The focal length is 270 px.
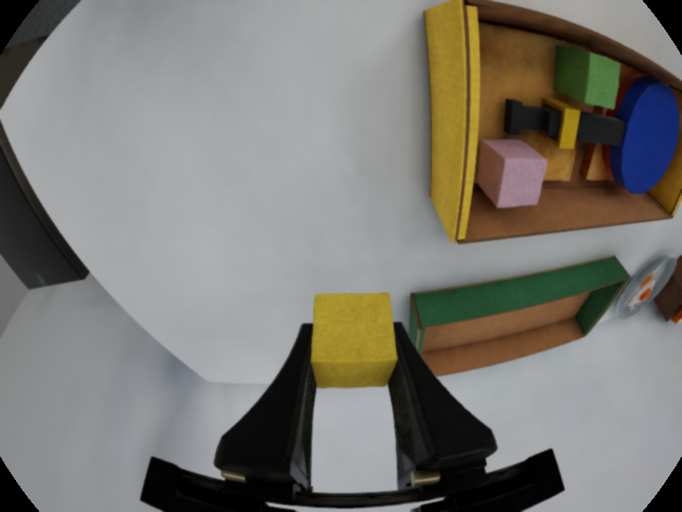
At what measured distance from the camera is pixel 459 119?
4.44 inches

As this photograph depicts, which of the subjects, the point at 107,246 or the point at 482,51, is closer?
the point at 482,51

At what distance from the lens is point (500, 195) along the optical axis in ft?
0.479

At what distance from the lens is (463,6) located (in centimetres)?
7.1

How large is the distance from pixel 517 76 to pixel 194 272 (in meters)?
0.330

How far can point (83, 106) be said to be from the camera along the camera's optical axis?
12.9cm

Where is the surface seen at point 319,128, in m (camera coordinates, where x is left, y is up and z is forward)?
(0.015, 0.085, 0.168)

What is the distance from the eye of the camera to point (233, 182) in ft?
0.637

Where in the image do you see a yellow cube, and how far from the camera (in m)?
[346,325], 0.111 m

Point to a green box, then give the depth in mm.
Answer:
[466,335], 348 mm

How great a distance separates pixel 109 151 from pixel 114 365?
71.6 centimetres

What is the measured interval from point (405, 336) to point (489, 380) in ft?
1.338

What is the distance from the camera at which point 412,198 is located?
0.206m

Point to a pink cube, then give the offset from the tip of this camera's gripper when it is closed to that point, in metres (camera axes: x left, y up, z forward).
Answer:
(499, 176), offset (-0.091, 0.088, 0.014)

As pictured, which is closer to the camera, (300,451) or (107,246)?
(300,451)

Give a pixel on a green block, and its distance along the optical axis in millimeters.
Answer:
[585, 84], 90 millimeters

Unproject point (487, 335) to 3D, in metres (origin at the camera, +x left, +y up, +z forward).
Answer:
(-0.219, -0.118, 0.353)

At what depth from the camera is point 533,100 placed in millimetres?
131

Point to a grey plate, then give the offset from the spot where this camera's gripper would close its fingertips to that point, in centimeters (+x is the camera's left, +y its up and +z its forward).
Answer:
(624,300), offset (-51.2, -4.2, 17.1)

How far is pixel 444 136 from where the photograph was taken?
5.55 inches

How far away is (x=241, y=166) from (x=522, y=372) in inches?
20.51

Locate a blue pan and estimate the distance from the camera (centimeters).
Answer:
(628, 163), 12.3 centimeters

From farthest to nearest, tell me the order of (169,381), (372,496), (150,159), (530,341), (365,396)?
(169,381) > (365,396) > (530,341) > (150,159) > (372,496)
